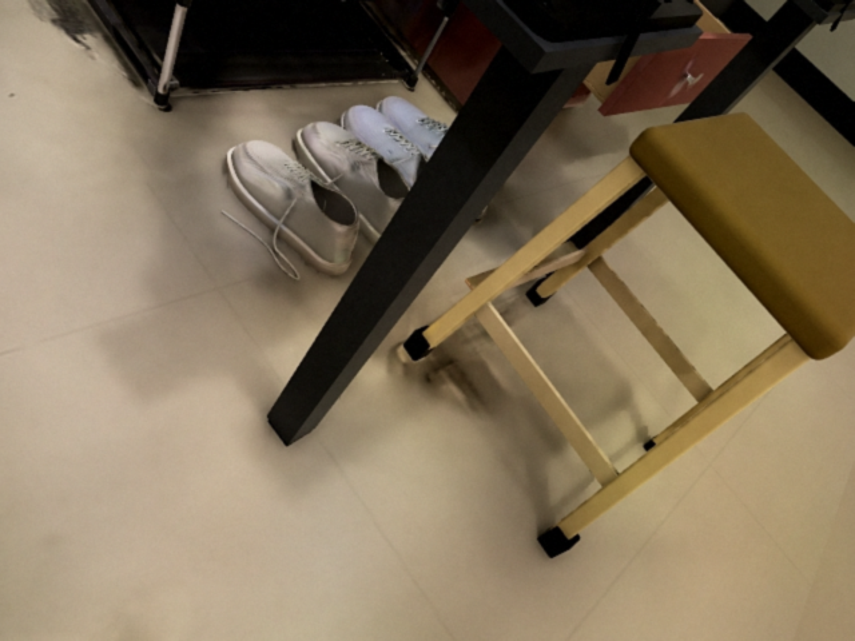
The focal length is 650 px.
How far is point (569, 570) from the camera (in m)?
0.840
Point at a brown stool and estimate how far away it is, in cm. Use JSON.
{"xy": [786, 263], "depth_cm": 59.1}
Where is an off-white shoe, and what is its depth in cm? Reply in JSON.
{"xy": [282, 187], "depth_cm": 88.9}
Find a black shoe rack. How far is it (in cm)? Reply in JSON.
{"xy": [318, 52], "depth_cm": 121.9}
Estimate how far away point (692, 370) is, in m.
0.950
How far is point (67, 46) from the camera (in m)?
0.946
